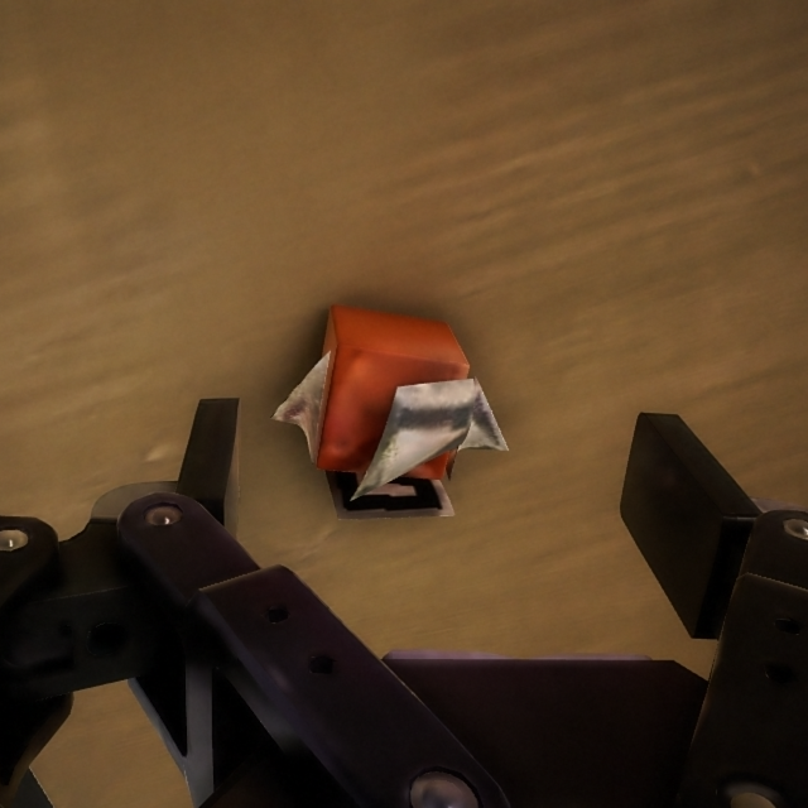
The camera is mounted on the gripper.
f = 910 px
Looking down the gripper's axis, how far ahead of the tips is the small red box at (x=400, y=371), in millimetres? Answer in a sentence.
Only counting the approach direction, the small red box at (x=400, y=371) is forward of the fingertip plane by 20 mm.
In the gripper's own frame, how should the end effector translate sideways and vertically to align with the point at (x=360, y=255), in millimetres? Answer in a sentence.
Move the gripper 10 mm to the left and 21 mm up.
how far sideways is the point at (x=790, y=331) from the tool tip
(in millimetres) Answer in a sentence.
The lateral move that lines the hand up with the point at (x=790, y=331) is 94 mm to the right.
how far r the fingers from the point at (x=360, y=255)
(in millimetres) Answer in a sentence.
The distance separating the point at (x=360, y=255) from the fingertips is 54 mm.
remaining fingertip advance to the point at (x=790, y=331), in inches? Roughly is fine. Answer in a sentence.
Projected onto the approach axis, the distance from the fingertips to the point at (x=790, y=331) comes to 2 in.
